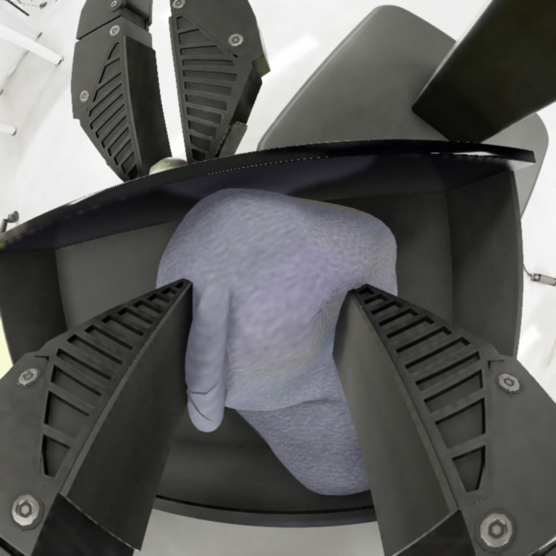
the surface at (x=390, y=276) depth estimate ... 0.088 m.
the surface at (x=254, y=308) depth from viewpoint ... 0.065 m.
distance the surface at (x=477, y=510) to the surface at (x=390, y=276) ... 0.079 m.
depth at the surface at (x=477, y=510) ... 0.016 m.
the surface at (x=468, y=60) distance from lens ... 0.230 m.
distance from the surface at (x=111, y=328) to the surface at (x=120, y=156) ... 0.067 m.
